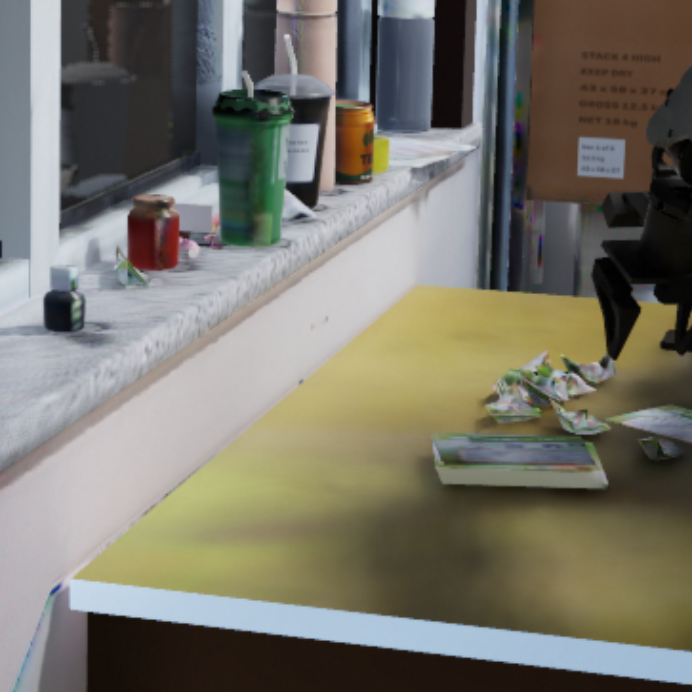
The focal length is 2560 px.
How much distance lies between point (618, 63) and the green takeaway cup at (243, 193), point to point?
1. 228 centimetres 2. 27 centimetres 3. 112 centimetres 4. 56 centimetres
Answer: 3.
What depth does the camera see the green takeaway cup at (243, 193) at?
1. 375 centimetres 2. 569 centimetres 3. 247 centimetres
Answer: 3.
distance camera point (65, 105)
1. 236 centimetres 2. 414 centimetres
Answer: 1.
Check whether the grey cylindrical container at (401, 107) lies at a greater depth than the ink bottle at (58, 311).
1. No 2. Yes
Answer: 2.
